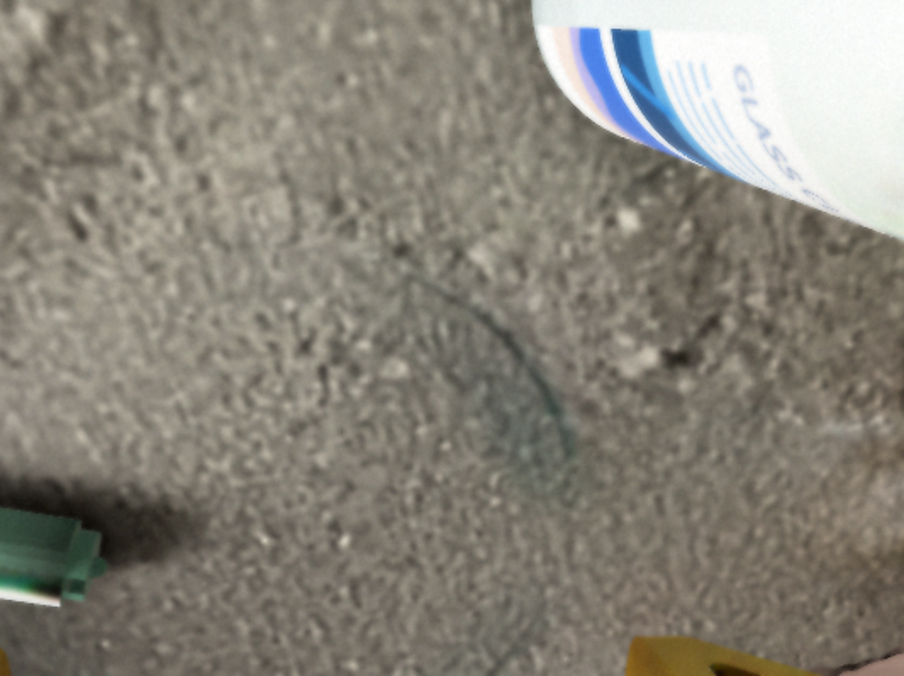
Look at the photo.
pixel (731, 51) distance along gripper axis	5.3cm
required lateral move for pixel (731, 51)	right
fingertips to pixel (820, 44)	5.8cm right, then 6.0cm up, then 3.4cm forward
